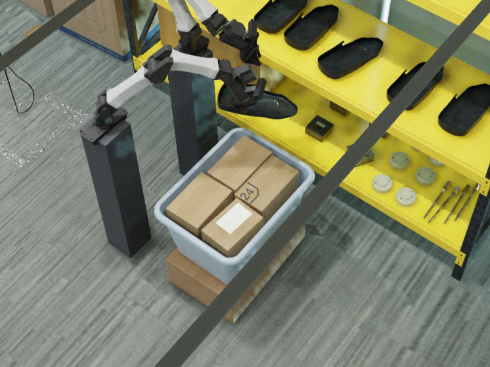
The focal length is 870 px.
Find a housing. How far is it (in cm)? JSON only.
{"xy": [464, 119], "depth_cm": 350.9}
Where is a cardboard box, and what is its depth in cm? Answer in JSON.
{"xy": [232, 166], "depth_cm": 362.9}
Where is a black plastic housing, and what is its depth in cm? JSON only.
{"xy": [271, 16], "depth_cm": 388.2}
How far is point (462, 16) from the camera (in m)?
2.868
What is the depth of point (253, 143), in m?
3.709
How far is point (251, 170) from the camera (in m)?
3.614
